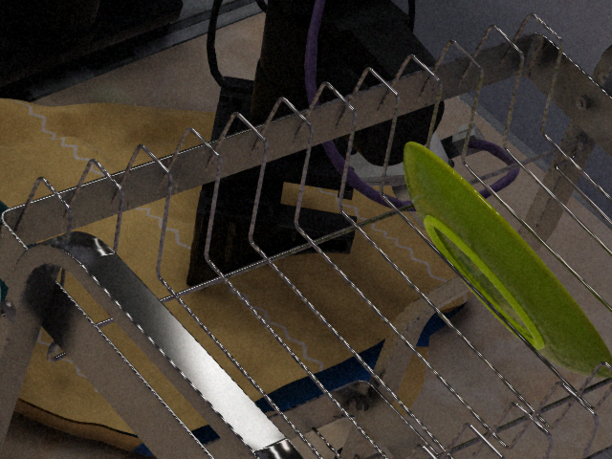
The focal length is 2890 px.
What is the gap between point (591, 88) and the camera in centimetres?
153.5

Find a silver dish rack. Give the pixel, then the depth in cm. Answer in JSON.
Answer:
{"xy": [543, 60], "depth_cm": 155.7}

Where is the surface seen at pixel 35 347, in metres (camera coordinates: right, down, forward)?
(-0.167, 0.073, 1.787)

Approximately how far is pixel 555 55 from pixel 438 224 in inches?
7.47

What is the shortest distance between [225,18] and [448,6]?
0.188 meters

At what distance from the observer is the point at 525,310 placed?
1.376 m

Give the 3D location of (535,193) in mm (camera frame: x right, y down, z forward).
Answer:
(162, -25, 2049)

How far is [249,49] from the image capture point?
2.086m

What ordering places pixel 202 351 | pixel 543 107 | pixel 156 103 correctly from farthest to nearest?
pixel 543 107 > pixel 156 103 > pixel 202 351

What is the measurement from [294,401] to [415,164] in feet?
1.523

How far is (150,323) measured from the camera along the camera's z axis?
124.3cm

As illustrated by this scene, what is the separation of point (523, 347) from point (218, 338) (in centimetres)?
22.5

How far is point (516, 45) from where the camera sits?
154.8 centimetres

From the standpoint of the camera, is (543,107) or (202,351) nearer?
(202,351)

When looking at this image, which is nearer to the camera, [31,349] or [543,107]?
[31,349]

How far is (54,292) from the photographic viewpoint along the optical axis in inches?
51.90

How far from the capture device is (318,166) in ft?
5.919

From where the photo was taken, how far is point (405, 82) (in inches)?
58.97
